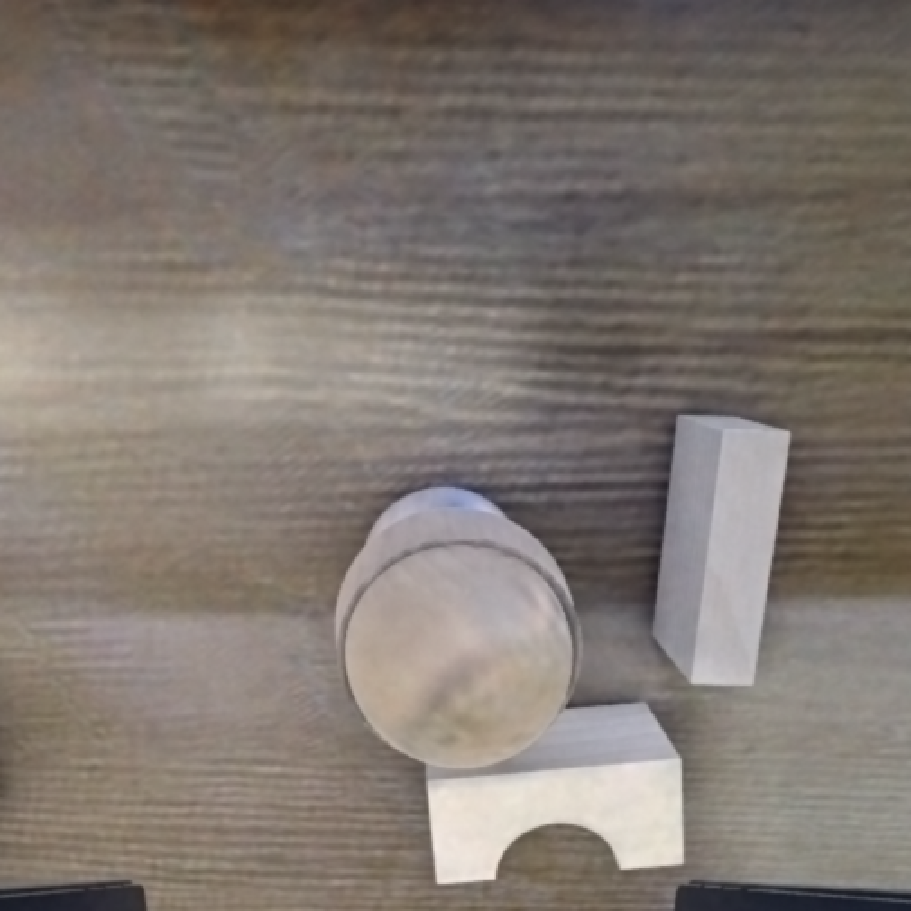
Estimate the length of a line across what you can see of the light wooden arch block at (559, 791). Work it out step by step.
True size ≈ 6.1 cm
Endpoints: (427, 802), (681, 781)
Size in pixels = √((681 - 427)² + (802 - 781)²) = 255 px
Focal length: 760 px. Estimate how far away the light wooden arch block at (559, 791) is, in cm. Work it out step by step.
Distance = focal length × true size / size in pixels = 760 × 6.1 / 255 = 18.2 cm
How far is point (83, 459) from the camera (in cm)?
19.9
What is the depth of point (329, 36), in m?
0.175
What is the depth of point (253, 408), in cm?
19.5
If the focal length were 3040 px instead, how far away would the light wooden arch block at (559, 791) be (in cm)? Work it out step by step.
Distance = focal length × true size / size in pixels = 3040 × 6.1 / 255 = 72.7 cm
